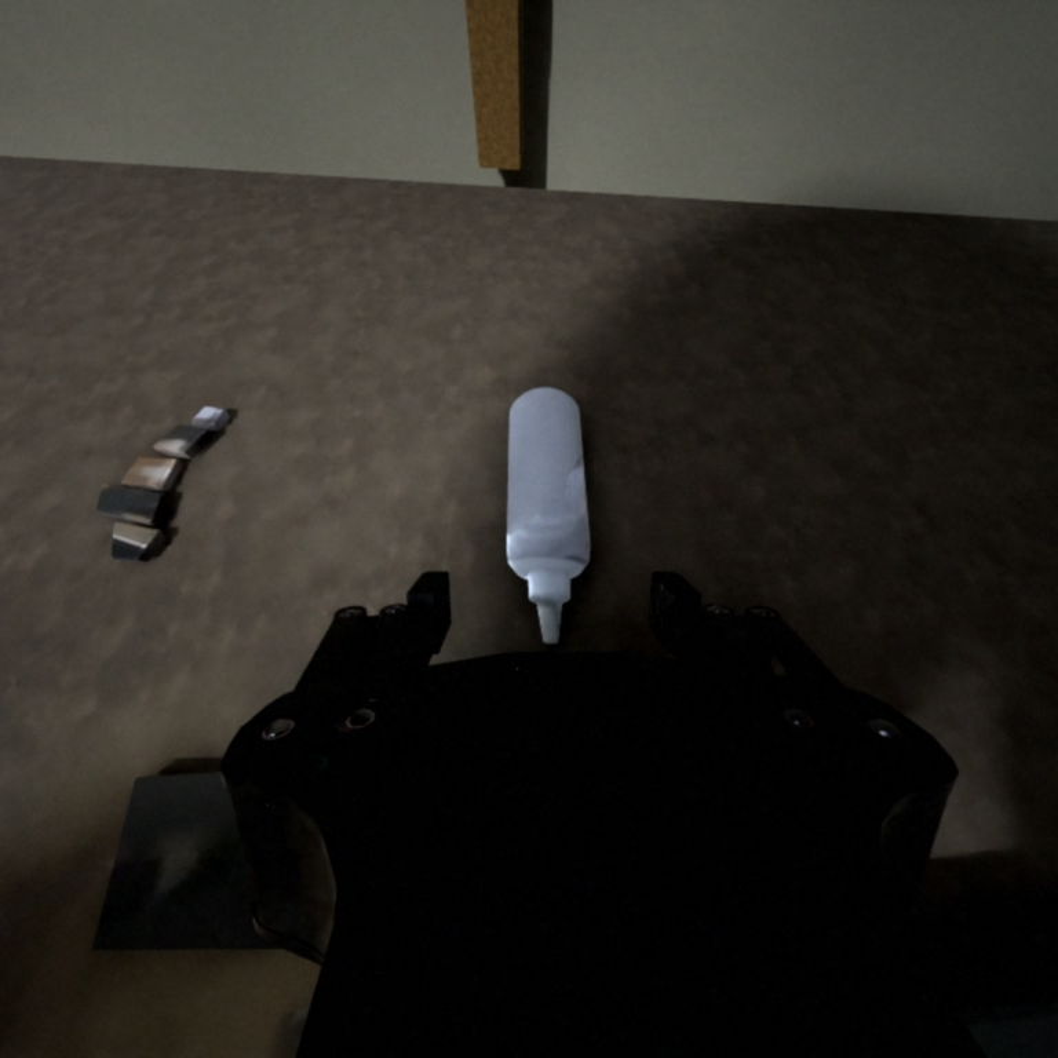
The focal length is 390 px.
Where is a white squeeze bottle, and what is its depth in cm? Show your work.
Position in the image: (537, 477)
Edges: (548, 387), (548, 643)
Size in pixels = 643 - 387 = 256 px
Actual size: about 12.7 cm
Depth = focal length * actual size / size in pixels = 390 * 12.7 / 256 = 19.3 cm
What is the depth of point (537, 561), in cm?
16.6
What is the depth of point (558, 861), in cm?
3.5
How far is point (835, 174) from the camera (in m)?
0.387
